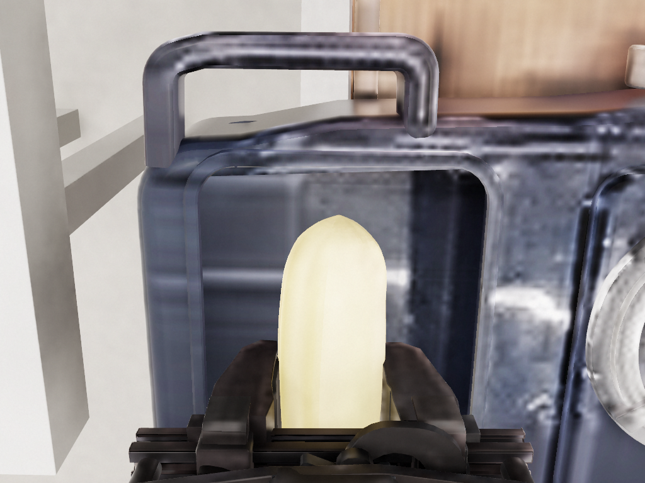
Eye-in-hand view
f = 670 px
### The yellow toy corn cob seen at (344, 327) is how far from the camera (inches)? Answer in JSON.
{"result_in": 7.1}

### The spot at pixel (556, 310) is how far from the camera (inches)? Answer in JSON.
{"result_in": 7.6}

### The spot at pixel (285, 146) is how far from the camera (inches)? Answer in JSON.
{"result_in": 7.1}

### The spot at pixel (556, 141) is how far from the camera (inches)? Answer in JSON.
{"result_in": 7.0}

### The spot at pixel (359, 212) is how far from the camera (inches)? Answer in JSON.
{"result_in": 8.4}

